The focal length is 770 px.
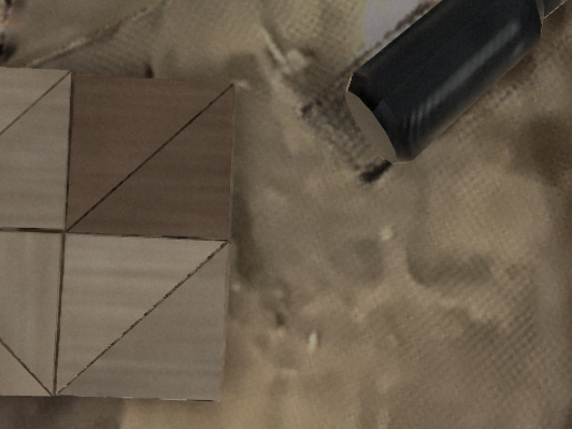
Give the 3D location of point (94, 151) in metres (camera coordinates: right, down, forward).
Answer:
(-0.060, -0.020, 0.245)

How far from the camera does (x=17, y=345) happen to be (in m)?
0.239

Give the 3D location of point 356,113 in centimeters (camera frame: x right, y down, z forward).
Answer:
(2.1, -3.0, 23.2)

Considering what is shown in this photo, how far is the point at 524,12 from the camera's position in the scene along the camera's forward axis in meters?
0.223

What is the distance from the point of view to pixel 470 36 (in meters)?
0.219

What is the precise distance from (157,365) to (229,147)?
0.072 meters

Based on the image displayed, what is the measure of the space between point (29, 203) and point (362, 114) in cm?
10.6

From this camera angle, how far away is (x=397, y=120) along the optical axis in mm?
215

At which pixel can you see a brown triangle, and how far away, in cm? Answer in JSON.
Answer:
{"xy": [165, 191], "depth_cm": 24.4}

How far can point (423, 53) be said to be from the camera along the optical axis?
217mm

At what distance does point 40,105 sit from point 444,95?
0.125 metres

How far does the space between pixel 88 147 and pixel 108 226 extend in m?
0.025

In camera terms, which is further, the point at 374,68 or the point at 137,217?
the point at 137,217

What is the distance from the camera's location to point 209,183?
24.5 centimetres

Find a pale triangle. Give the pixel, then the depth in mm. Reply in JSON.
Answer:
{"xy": [23, 261], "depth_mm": 241}

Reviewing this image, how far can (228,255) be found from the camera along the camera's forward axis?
248mm

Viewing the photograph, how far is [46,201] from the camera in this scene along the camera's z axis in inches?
9.57

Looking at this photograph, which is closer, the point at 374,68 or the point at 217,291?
the point at 374,68
